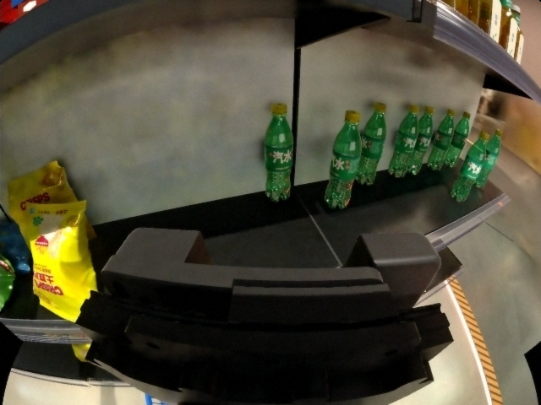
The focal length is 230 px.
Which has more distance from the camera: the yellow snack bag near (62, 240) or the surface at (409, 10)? yellow snack bag near (62, 240)
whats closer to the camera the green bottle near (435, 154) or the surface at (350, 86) surface at (350, 86)
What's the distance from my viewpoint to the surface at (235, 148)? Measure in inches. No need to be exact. 20
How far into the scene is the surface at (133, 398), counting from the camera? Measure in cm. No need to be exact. 59
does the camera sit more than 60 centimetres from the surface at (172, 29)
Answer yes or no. No
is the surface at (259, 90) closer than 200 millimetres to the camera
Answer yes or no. No
